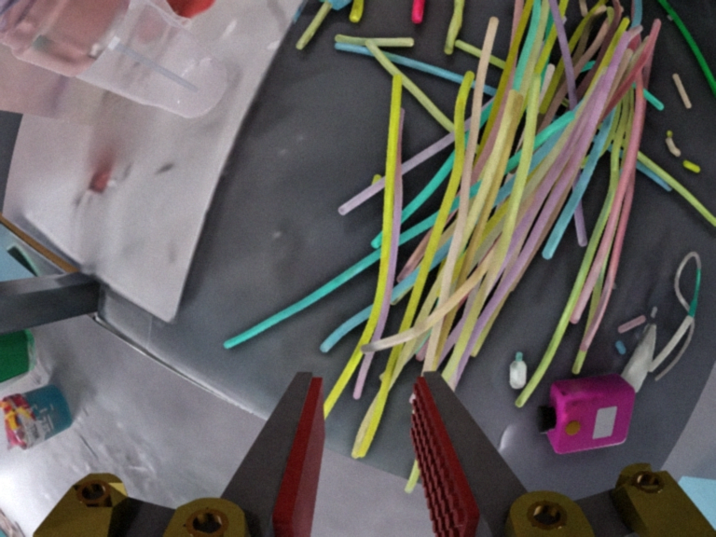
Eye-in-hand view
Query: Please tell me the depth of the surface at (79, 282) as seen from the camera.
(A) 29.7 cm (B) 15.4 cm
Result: A
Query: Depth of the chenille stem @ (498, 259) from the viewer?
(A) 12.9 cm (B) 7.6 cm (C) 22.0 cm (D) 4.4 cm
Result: C
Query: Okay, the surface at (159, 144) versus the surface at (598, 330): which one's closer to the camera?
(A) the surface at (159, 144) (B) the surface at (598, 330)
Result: B
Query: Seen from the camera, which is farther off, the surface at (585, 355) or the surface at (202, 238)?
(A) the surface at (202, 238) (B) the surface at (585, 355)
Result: A
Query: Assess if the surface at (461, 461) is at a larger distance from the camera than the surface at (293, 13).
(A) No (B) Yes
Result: A
